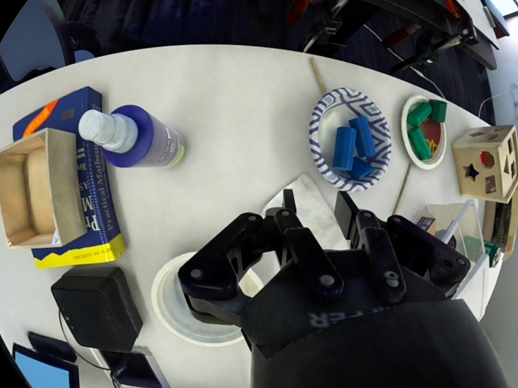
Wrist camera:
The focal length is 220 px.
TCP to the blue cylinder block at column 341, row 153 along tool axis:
5.4 inches
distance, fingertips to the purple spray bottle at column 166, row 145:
5.6 inches
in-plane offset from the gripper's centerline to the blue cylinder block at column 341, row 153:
right: 2.4 inches; up: 0.1 inches
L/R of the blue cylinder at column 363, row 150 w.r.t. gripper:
right
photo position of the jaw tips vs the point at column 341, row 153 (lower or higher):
lower
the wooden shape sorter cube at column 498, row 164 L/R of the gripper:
right
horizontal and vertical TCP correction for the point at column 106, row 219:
left: 10.1 inches; down: 2.0 inches
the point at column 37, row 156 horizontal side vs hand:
left
